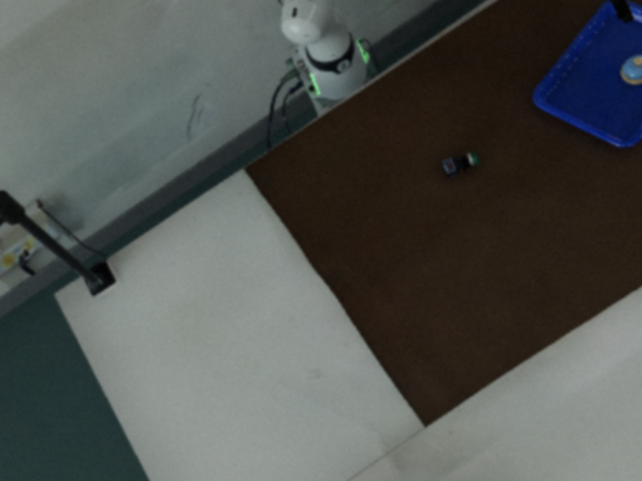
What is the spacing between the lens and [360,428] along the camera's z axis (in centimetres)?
198.9

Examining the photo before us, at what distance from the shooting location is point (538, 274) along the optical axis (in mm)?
2048

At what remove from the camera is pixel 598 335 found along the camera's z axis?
1.964m

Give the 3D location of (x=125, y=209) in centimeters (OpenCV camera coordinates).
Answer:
(-67.1, -10.5, 317.7)

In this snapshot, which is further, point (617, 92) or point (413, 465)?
point (617, 92)

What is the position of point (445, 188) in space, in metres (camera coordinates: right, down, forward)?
(0.285, -0.118, 2.187)

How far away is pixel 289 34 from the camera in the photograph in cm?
215.6

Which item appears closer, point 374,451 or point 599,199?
point 374,451

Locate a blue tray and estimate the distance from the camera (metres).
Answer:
[581,77], 2.227 metres

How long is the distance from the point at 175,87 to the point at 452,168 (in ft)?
3.482

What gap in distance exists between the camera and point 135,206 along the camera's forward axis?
10.409 feet

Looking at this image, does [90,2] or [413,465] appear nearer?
[413,465]

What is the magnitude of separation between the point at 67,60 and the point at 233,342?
97.5 cm

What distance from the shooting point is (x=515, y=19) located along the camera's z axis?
2.340 metres

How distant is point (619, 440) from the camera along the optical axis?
73.43 inches

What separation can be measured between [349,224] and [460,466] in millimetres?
621

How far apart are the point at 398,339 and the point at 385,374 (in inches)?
3.29

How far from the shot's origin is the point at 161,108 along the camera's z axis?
2.907 metres
